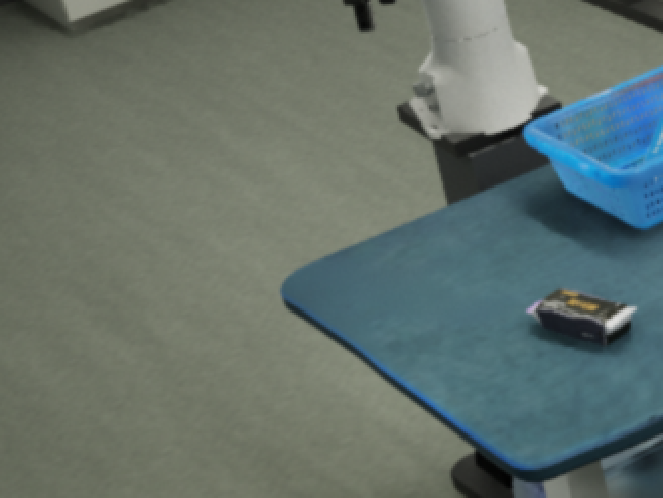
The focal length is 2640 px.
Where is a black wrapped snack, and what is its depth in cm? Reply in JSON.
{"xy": [607, 319], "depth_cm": 307.2}
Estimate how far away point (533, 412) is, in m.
2.98
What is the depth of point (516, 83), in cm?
370.7
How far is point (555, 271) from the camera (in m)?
3.30
